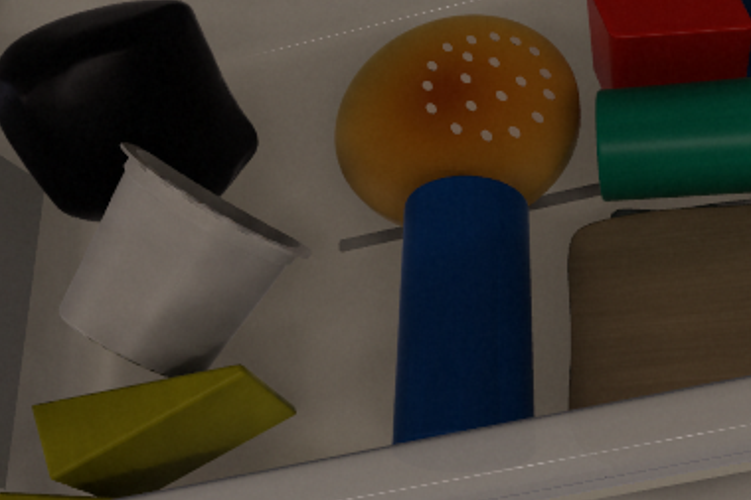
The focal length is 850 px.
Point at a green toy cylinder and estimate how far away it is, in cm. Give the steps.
Position in the image: (688, 129)
Edges: (729, 79), (736, 193)
Span in pixels = √((736 − 729)² + (193 − 79)²) = 114 px
True span ≈ 2.7 cm
Depth = focal length × true span / span in pixels = 850 × 2.7 / 114 = 20.1 cm
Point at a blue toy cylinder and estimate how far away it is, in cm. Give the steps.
Position in the image: (481, 269)
Edges: (399, 310), (531, 307)
Span in pixels = √((531 − 399)² + (310 − 307)²) = 132 px
True span ≈ 2.9 cm
Depth = focal length × true span / span in pixels = 850 × 2.9 / 132 = 18.7 cm
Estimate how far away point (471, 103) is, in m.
0.22
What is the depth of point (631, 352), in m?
0.19
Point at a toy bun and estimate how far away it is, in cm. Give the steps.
Position in the image: (491, 105)
Edges: (334, 137), (578, 95)
Span in pixels = √((578 − 334)² + (137 − 95)²) = 248 px
True span ≈ 6.7 cm
Depth = focal length × true span / span in pixels = 850 × 6.7 / 248 = 23.0 cm
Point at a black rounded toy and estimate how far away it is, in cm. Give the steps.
Position in the image: (135, 89)
Edges: (24, 165), (217, 64)
Span in pixels = √((217 − 24)² + (165 − 64)²) = 218 px
True span ≈ 5.4 cm
Depth = focal length × true span / span in pixels = 850 × 5.4 / 218 = 21.1 cm
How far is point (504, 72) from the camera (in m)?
0.22
